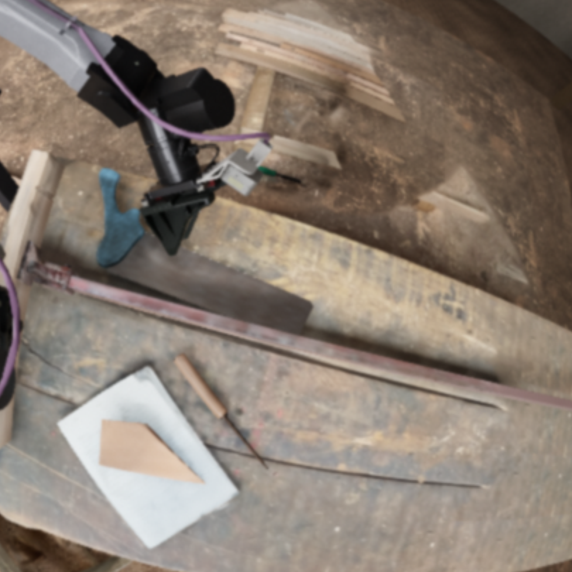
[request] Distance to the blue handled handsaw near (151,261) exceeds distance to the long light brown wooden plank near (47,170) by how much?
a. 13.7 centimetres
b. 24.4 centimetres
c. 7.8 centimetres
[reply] a
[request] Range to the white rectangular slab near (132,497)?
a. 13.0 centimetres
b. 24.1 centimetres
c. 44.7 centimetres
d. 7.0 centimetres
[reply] c
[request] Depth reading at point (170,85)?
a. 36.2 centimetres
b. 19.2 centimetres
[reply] a
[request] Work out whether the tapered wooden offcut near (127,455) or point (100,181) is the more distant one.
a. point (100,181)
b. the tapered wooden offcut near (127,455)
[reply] a
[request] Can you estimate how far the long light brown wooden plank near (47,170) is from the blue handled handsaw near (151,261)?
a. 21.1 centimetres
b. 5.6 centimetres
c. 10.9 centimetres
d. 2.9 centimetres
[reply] a
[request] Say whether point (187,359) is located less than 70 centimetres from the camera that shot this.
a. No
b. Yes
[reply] b
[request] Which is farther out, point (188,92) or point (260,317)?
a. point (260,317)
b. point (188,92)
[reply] a
